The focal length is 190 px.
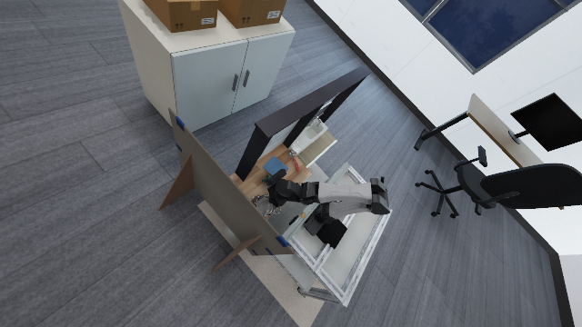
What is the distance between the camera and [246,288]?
3.883 ft

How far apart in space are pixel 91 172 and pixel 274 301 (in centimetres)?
132.3

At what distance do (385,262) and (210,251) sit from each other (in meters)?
1.423

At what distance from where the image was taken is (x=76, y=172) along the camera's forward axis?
109.0cm

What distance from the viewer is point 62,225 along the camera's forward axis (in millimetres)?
978

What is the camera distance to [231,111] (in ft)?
5.215

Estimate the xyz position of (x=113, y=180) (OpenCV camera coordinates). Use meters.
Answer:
(-1.044, 0.099, 1.142)

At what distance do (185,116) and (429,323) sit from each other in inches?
96.26

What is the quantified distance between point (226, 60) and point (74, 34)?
131.7 centimetres

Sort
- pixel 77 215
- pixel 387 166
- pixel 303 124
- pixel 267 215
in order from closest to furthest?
pixel 267 215
pixel 303 124
pixel 77 215
pixel 387 166

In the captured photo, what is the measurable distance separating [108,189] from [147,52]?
792 millimetres

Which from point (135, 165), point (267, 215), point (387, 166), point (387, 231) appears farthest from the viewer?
point (387, 166)

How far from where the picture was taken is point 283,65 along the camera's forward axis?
2.262 meters

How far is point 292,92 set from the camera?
212.9 cm

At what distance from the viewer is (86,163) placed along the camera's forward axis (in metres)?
1.126

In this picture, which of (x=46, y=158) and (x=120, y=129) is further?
(x=120, y=129)

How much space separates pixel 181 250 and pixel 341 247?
36.00 inches

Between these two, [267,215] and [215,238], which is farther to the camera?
[215,238]

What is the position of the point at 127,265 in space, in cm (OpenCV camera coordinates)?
(-85.0, 53.3, 101.3)

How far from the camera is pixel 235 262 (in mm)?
1218

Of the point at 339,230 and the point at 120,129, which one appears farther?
the point at 120,129

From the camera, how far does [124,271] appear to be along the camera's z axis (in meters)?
0.999

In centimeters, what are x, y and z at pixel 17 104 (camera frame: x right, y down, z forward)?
(-156.3, -34.1, 111.3)
